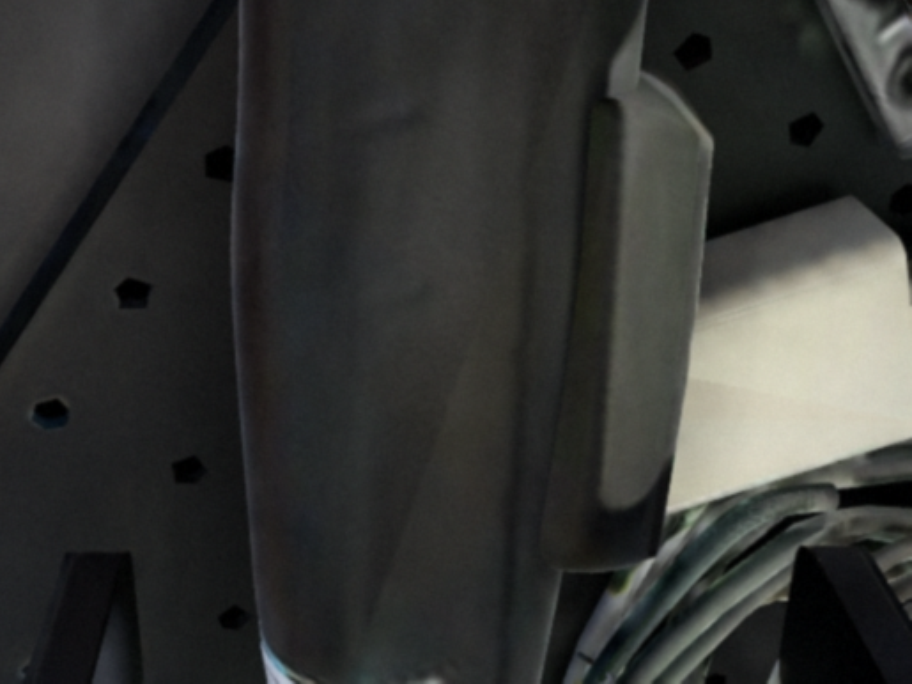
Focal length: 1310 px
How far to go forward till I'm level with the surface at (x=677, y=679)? About 0.047 meters.
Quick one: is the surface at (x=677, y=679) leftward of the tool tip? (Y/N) N.
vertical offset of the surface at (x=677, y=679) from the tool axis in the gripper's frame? Down: 0.060 meters.
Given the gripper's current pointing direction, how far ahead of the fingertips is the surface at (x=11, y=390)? About 0.038 meters.
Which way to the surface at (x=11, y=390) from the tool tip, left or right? Left.
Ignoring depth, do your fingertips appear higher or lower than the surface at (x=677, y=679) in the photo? Higher.
